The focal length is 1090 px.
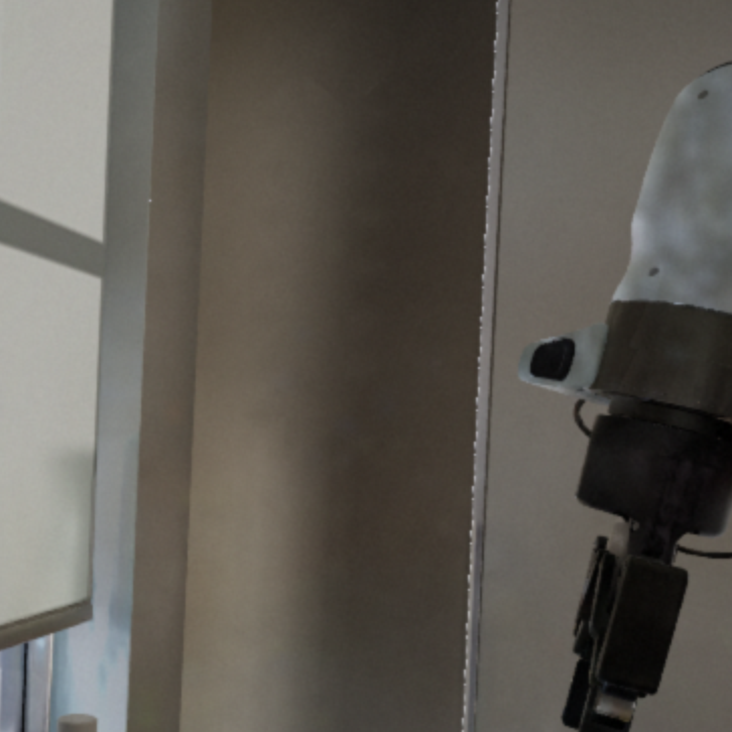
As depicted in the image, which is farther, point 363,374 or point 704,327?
point 363,374

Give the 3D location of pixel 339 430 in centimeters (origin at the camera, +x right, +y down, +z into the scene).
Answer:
(-5.2, 12.5, 210.7)

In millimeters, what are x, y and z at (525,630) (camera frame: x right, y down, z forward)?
(292, 486, 1998)

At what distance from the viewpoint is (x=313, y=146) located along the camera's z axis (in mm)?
2161

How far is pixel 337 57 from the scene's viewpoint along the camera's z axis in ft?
7.101

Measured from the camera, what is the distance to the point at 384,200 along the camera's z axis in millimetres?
2123

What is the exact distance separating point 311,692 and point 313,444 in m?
0.483

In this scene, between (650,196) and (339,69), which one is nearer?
(650,196)

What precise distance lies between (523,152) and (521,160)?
0.049 ft

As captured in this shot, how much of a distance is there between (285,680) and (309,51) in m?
1.229

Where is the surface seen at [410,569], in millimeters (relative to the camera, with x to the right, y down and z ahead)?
(84, 387, 2057)

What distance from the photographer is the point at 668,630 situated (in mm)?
490

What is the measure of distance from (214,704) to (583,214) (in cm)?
117.5

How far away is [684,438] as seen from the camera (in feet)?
1.730

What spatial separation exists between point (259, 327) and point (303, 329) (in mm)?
91

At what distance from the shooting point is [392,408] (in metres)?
2.089

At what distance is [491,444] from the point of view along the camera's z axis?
2.038 m

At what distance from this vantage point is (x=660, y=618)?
1.609 feet

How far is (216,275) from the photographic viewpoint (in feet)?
7.164

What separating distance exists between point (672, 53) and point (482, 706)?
1.224m

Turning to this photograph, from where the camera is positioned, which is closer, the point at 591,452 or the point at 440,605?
the point at 591,452
